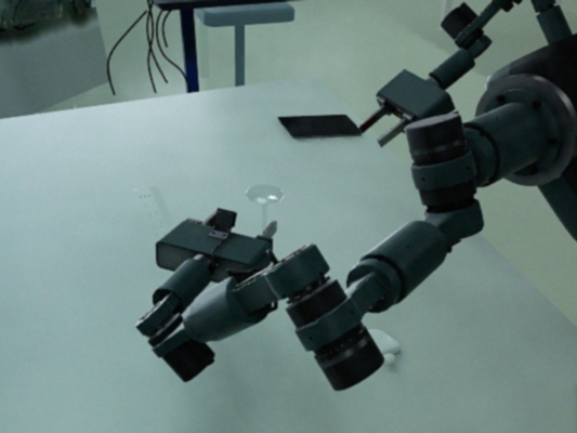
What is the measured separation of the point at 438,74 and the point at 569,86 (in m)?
0.41

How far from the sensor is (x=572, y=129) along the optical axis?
40.01 inches

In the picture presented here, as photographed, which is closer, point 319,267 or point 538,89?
point 319,267

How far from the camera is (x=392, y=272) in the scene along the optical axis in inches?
31.00

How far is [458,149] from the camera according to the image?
0.93 metres

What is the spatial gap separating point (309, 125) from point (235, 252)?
99.9cm

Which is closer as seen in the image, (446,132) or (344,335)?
(344,335)

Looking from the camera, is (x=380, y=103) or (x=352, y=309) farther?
(x=380, y=103)

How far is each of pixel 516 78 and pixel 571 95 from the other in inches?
3.25

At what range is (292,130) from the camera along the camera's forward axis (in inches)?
77.35

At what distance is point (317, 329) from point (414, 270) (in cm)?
16.5

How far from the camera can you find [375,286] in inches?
30.66

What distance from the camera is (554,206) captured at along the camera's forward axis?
1.16m

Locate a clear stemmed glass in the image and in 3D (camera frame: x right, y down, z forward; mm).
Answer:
(271, 193), at (-30, -40, 1257)

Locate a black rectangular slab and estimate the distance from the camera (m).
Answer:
[341, 121], 2.023 m

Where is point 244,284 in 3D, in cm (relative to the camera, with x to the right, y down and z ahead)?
(-4.9, 7.4, 80.8)

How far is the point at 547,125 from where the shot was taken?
1.03 meters

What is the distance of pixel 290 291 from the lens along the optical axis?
70.6 cm

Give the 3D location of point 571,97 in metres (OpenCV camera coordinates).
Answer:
(0.408, -0.171, 1.055)
